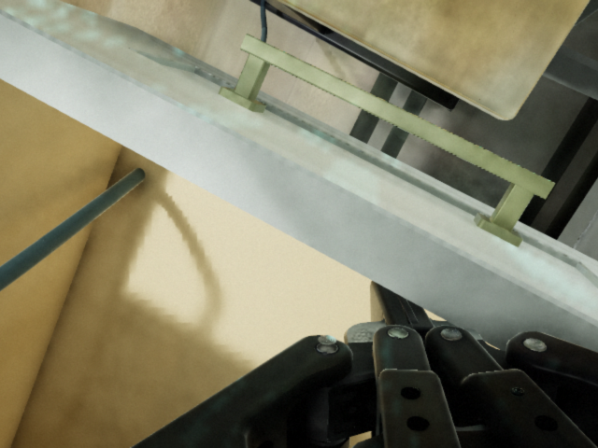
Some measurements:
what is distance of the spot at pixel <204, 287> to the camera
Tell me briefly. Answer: 321 mm from the camera.
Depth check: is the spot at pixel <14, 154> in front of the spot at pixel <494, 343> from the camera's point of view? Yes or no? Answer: no
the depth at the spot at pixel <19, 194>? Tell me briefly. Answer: Looks like 251 mm.
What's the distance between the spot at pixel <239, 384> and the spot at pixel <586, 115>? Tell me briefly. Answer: I get 956 mm.
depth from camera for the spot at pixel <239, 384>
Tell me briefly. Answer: 103 mm, roughly.
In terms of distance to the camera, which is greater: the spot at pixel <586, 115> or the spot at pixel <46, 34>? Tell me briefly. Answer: The spot at pixel <586, 115> sits farther back.
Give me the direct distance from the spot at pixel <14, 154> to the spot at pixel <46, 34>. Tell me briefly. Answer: Straight line: 103 mm.
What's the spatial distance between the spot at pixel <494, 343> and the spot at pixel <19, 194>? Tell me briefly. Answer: 228 mm or so.
